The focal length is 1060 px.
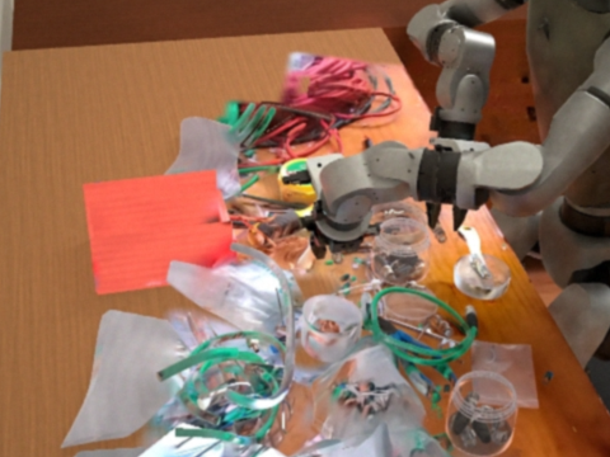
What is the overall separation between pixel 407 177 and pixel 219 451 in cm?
34.6

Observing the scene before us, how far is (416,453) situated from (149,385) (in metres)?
0.29

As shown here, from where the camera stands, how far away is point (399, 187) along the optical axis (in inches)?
44.98

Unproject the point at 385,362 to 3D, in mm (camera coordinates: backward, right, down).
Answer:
(-1155, 88, 146)

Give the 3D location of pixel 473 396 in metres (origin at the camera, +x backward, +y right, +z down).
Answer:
(-1.110, 0.177, 0.177)

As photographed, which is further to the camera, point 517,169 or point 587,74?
point 587,74

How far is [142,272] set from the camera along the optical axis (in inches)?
50.18

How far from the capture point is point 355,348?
46.15 inches

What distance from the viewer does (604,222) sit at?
4.594 ft

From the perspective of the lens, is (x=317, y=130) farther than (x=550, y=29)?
Yes

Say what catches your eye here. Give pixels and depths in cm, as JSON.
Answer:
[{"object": "red bin", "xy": [178, 212], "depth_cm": 137.3}, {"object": "grey translucent sheet", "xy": [134, 338], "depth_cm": 119.8}]

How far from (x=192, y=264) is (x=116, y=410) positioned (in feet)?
0.79

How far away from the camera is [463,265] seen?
133.1 centimetres

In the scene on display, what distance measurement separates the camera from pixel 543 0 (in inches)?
50.02

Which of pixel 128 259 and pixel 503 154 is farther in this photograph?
pixel 128 259

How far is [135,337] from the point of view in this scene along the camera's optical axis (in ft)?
3.94

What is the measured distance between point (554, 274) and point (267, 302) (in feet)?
1.46

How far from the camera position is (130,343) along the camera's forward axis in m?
1.19
